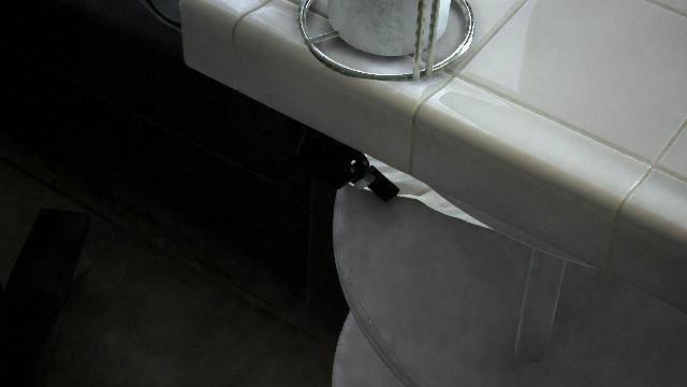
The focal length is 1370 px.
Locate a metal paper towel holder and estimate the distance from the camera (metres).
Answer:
(302,23), 0.981 metres

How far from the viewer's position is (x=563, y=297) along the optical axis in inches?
48.42

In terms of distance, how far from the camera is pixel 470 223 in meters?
1.289

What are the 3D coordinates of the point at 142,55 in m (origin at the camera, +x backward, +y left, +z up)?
(-1.753, 0.258, 0.177)

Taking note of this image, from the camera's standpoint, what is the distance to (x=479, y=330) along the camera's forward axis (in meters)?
1.203

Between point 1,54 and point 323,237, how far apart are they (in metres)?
0.604

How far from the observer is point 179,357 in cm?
193.2

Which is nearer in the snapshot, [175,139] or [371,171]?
[371,171]

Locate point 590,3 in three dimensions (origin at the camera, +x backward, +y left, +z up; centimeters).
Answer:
(-101.4, -18.4, 14.1)

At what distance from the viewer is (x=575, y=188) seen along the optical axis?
0.882 meters

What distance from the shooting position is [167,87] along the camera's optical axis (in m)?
1.765

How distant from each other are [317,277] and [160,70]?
0.377m

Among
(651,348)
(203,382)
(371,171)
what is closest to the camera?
(651,348)

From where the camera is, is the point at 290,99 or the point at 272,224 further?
the point at 272,224

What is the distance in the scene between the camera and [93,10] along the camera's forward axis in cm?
177.5

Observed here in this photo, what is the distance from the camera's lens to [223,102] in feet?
5.657

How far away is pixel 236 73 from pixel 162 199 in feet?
3.509

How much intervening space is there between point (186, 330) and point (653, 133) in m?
1.154
